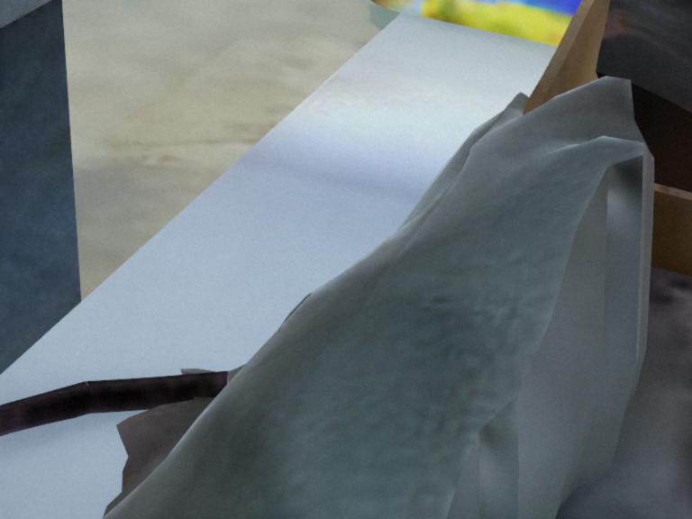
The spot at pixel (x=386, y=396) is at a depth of 7.4 inches.
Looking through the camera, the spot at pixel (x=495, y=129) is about 10.2 inches away.
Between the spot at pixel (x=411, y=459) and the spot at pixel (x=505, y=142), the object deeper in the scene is the spot at pixel (x=505, y=142).
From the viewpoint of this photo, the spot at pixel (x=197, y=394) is 10.5 inches away.
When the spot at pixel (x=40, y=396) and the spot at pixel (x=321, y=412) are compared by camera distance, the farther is the spot at pixel (x=40, y=396).
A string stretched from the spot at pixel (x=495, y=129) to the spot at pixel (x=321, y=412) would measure 3.7 inches.
